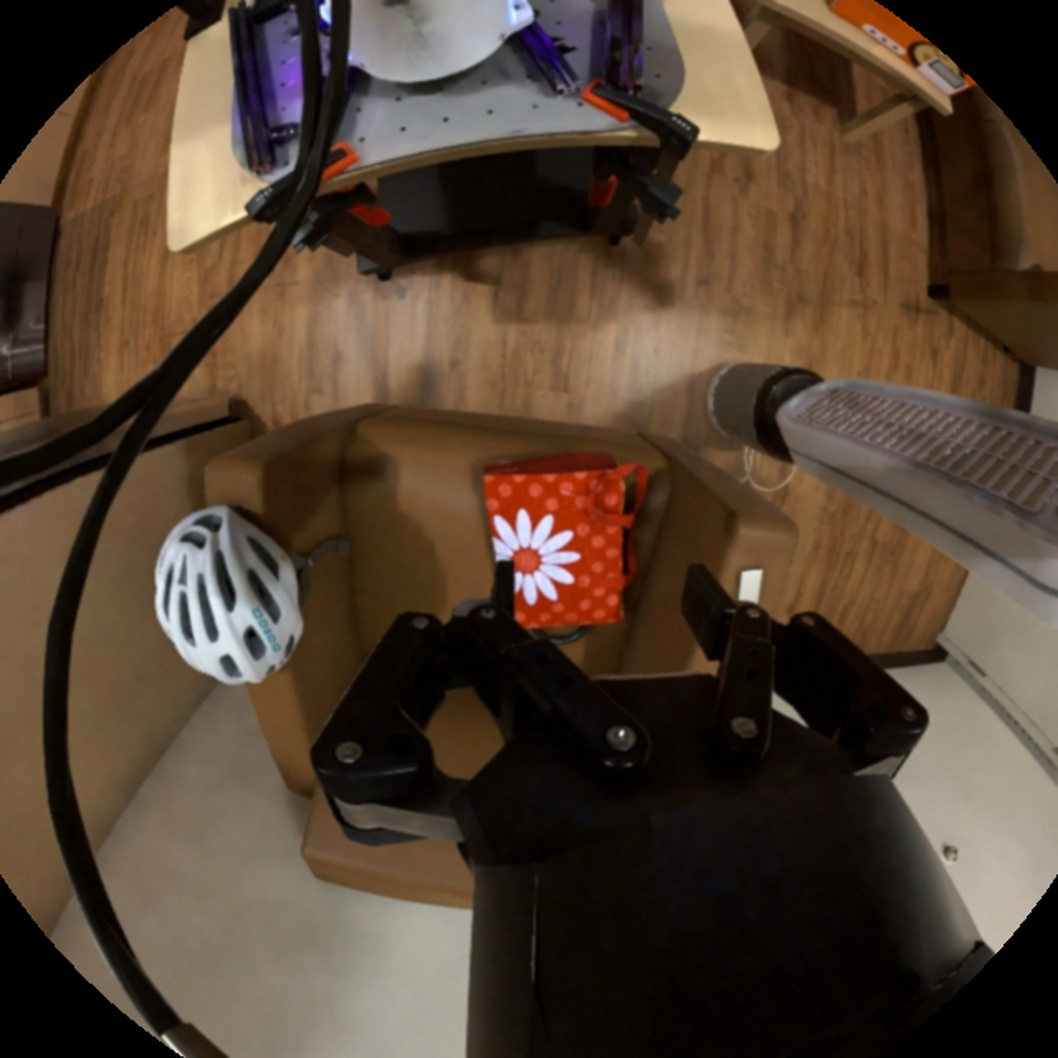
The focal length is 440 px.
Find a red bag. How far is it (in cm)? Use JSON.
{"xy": [534, 506], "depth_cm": 63.3}
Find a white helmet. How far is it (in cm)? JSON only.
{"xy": [222, 635], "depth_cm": 39.1}
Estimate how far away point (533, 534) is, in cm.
64.9
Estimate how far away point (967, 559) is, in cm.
31.6
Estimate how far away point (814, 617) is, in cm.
11.5
